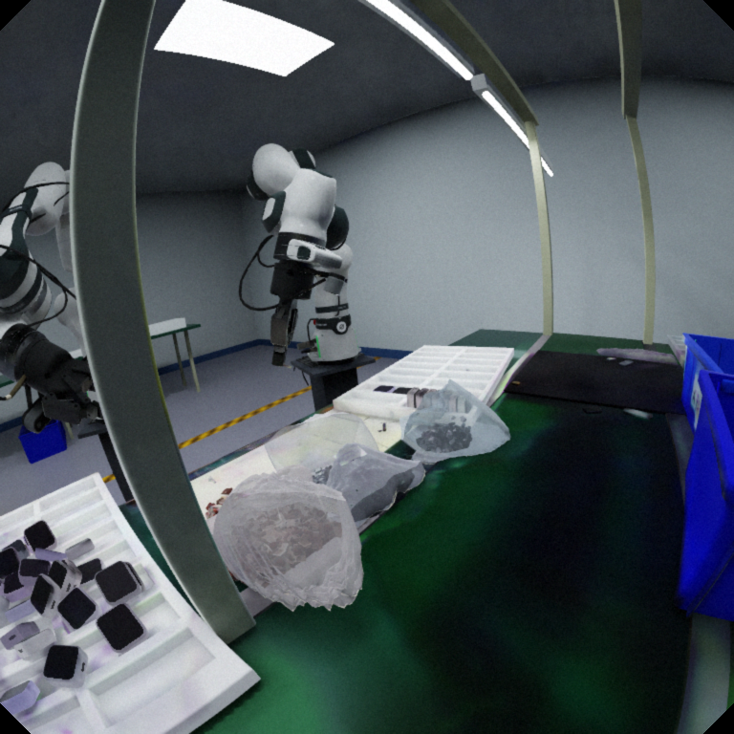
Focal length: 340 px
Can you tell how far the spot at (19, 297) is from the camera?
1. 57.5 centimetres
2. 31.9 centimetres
2.
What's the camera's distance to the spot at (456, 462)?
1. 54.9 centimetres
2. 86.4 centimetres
1.
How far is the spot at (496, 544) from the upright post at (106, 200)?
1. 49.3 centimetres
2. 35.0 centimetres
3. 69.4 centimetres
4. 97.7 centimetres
1.
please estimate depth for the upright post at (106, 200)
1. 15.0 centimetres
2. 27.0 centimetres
1.
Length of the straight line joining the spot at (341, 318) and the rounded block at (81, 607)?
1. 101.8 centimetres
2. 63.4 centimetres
1.
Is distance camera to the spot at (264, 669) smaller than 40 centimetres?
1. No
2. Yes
2.
